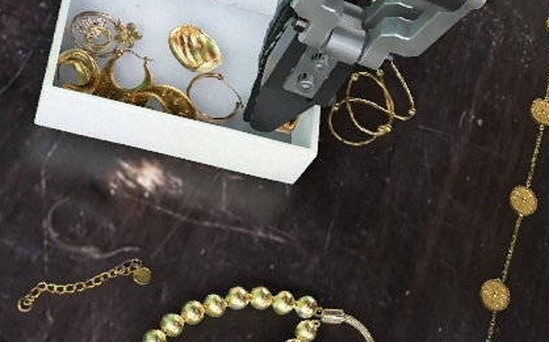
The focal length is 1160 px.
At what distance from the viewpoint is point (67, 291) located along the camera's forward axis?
34.3 cm

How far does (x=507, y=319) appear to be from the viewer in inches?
15.16

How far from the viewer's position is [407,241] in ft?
1.267

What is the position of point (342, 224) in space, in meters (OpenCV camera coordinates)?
(0.022, 0.018, 0.382)

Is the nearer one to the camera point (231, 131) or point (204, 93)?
point (231, 131)

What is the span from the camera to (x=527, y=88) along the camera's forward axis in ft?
1.408

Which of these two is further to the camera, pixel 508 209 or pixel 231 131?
pixel 508 209

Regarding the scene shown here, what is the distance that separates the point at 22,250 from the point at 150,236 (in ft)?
0.125

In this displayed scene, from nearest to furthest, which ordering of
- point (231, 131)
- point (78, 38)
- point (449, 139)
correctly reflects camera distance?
point (231, 131), point (78, 38), point (449, 139)

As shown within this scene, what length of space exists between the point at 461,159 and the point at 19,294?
0.159 metres

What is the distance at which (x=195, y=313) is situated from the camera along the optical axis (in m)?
0.346

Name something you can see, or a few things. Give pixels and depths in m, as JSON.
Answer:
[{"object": "oval gold earring", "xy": [191, 50], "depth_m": 0.388}, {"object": "thin gold chain", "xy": [381, 127], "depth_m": 0.397}, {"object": "gold disc necklace", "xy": [547, 115], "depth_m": 0.424}]

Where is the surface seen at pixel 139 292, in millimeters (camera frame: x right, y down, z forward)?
(-40, 36, 351)

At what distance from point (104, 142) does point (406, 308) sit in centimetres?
11.0

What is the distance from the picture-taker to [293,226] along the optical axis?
37.6cm

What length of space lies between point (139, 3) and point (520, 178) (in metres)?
0.147

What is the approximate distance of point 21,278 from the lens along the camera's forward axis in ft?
1.125

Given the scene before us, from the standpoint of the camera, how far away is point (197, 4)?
39.9 cm
